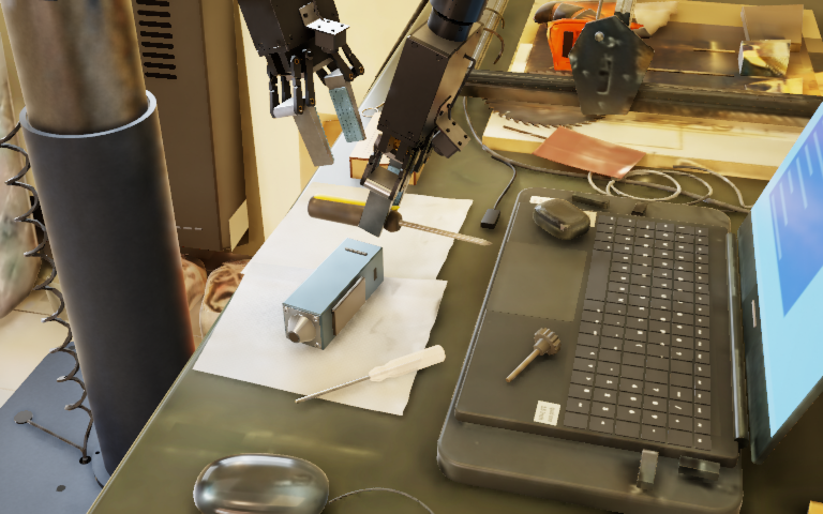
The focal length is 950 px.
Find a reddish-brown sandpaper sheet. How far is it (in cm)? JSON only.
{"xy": [619, 159], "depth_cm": 118.7}
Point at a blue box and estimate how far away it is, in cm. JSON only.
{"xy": [316, 308], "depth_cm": 87.8}
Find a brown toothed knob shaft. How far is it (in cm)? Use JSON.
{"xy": [549, 347], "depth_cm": 83.0}
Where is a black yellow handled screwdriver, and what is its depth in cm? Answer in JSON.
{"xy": [319, 207], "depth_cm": 96.0}
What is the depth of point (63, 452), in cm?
145.5
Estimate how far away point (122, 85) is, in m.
1.078
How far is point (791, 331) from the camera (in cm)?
76.7
